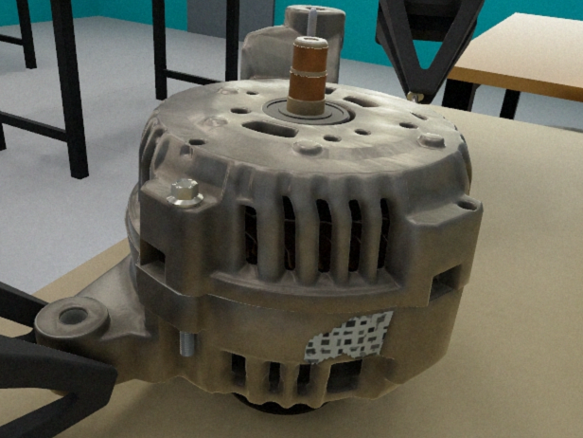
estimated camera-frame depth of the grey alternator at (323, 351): 18 centimetres
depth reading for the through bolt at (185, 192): 16 centimetres
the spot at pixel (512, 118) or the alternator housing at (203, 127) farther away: the spot at pixel (512, 118)
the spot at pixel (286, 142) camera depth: 17 centimetres
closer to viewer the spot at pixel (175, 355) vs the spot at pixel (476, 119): the spot at pixel (175, 355)
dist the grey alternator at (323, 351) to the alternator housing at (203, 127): 8 centimetres
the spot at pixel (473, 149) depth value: 58 centimetres
